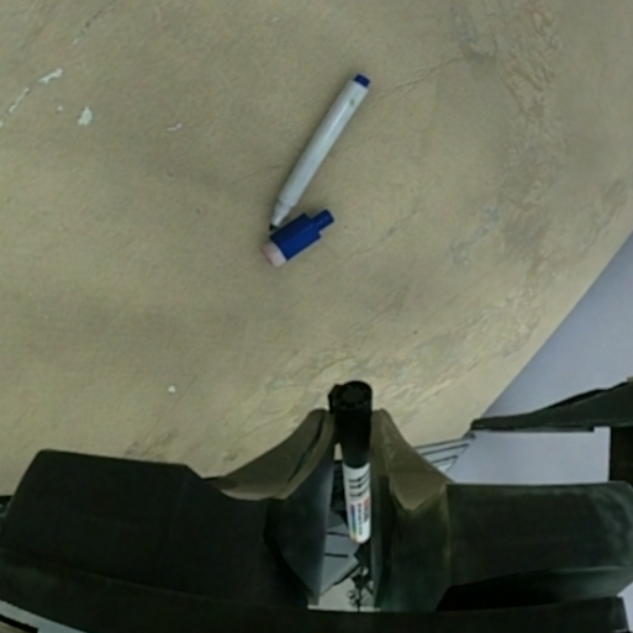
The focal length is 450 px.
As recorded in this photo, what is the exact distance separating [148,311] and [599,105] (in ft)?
1.205

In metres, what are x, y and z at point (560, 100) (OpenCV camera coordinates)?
(0.171, -0.165, 0.267)

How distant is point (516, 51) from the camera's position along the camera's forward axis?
0.721ft

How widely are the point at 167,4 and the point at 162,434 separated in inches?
9.63

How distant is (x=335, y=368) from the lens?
1.110 feet

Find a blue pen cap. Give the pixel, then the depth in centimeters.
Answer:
[301,226], 22.3 centimeters

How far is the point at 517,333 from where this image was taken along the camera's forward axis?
1.651 feet

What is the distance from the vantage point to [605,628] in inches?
0.87

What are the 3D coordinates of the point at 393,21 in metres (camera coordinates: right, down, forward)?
(0.031, -0.140, 0.177)

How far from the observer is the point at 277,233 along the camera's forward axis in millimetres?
226

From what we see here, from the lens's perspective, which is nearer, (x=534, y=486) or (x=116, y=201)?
(x=534, y=486)

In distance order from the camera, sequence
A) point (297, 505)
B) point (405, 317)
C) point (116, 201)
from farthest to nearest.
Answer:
point (405, 317), point (116, 201), point (297, 505)

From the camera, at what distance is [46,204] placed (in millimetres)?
154

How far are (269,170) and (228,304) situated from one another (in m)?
0.077

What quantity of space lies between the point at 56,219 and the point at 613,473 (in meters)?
0.278

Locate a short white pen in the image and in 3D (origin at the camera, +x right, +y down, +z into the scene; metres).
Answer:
(354, 88), at (0.015, -0.104, 0.185)

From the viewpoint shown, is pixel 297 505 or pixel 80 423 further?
pixel 80 423

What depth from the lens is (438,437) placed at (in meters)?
0.591

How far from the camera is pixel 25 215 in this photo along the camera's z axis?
0.495ft
